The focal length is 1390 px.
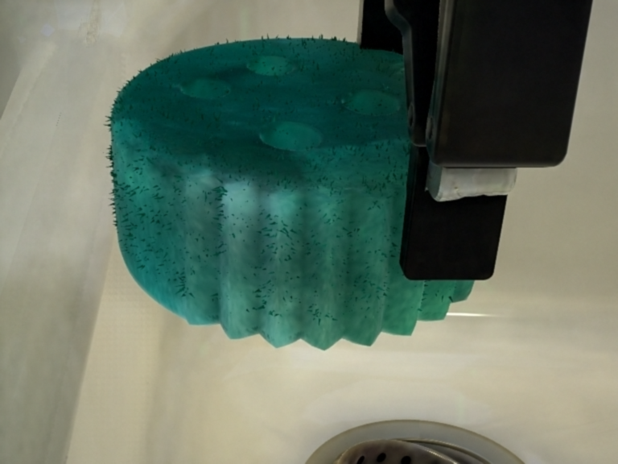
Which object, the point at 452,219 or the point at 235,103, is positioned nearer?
the point at 452,219

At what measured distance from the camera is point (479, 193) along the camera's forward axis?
30.0cm

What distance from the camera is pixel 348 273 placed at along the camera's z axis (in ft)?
1.07

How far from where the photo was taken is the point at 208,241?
1.066 feet

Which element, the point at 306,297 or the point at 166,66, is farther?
the point at 166,66

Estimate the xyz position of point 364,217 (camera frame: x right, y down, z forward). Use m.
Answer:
(0.013, -0.003, 0.316)

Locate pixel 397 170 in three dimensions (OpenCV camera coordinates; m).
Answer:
(0.021, -0.014, 0.325)

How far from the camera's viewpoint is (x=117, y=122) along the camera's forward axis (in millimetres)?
340

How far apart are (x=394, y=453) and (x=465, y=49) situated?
420mm

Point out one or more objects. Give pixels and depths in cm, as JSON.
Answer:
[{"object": "teal scrub sponge", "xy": [283, 246], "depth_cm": 31.6}]

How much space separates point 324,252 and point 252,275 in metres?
0.02

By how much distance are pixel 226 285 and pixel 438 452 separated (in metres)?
0.36

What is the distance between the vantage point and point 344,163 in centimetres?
32.6

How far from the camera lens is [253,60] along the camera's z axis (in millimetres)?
373

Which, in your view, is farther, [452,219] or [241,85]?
[241,85]

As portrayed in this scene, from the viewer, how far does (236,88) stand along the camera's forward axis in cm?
35.5

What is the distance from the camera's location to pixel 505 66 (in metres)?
0.27
